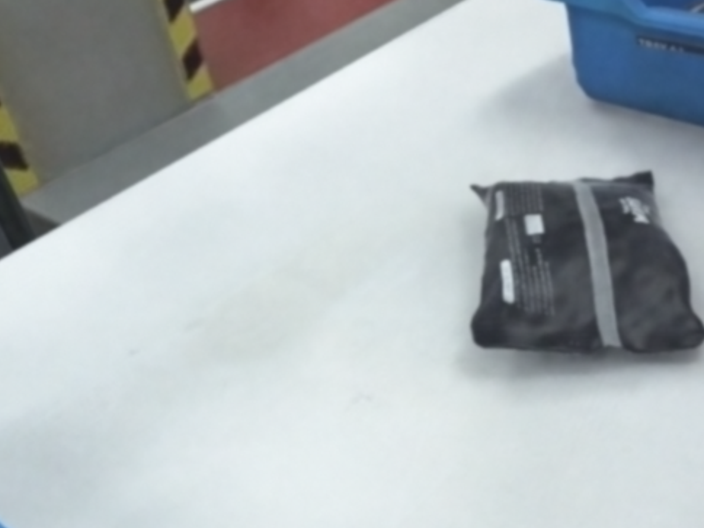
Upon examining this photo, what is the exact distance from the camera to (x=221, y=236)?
0.481m

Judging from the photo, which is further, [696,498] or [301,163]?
[301,163]

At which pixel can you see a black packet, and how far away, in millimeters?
(568, 262), 351 millimeters

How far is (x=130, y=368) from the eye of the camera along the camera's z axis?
396 millimetres

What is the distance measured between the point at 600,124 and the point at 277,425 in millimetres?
277

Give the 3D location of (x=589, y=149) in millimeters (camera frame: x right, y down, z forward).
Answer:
(132, -64, 483)

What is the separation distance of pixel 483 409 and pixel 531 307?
1.75 inches

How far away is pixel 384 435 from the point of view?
329 mm

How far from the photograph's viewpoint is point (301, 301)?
414 mm

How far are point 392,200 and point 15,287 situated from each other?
0.690 feet

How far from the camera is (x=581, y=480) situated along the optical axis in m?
0.294

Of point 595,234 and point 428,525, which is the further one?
point 595,234

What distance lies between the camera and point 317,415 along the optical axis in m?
0.346

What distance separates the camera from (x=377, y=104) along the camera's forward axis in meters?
0.590

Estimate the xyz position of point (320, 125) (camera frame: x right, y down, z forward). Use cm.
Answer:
(-2.1, -9.1, 57.8)

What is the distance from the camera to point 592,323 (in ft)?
1.109

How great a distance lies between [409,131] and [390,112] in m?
0.035
